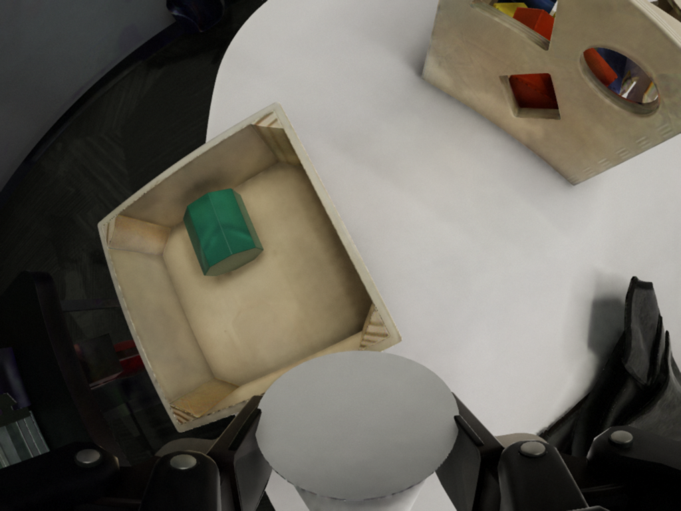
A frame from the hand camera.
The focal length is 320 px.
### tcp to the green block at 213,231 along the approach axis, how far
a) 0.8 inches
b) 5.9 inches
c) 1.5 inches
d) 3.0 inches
d

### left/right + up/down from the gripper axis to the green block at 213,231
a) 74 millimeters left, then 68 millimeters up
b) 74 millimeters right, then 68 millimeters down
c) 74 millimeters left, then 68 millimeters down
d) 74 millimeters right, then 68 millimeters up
a

